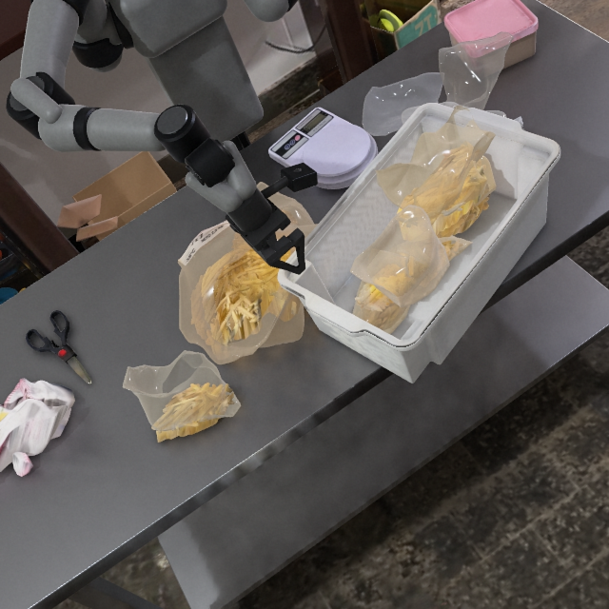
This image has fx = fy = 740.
Prompt: How far is the white cloth at (45, 402) away from point (45, 249)?
Response: roughly 3.9 ft

Prompt: Find the distance between the white cloth at (45, 402) and the camera.
Response: roughly 4.3 ft

Prompt: Can you tell if point (73, 314) is closer to the camera than point (377, 492)? Yes or no?
Response: yes

Prompt: What is the depth value of point (260, 422)?
Response: roughly 4.0 ft

